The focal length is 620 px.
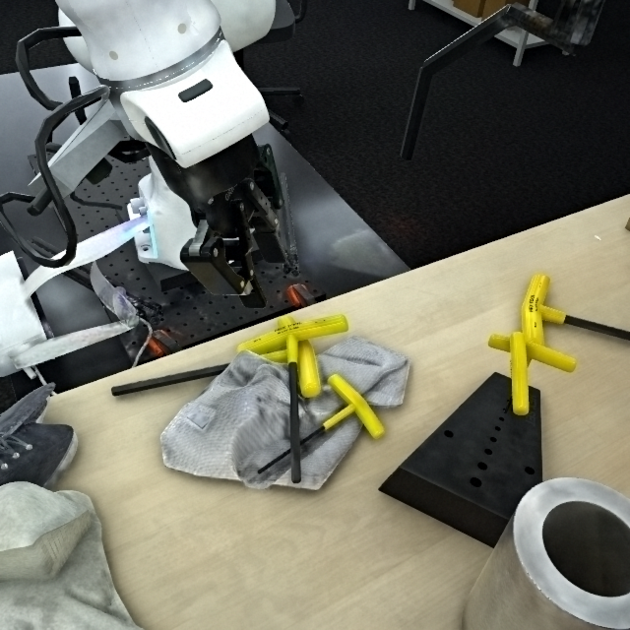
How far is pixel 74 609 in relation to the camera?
0.47 meters

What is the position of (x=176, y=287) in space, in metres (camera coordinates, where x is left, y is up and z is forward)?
(0.209, 0.041, 0.937)

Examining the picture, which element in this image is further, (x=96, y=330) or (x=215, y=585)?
(x=96, y=330)

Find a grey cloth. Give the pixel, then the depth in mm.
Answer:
(228, 410), 588 mm

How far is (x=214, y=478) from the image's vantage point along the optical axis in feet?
1.93

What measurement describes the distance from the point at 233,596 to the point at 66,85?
130.0 cm

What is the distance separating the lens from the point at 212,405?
600 mm

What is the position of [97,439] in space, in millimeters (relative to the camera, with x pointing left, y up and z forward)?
(214, -123, 614)

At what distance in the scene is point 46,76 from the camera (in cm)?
146.3

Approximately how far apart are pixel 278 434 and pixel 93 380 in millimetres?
329

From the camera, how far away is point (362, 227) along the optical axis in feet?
3.58

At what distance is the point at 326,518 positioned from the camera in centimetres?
56.6

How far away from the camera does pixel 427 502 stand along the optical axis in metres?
0.56

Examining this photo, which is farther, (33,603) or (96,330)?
(96,330)

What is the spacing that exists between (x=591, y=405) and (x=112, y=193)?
850 mm

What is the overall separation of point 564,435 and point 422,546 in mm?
205

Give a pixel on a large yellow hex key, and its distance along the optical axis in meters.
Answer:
[120, 390], 0.645 meters

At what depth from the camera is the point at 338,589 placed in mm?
521

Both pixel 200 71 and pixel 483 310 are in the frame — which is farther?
pixel 483 310
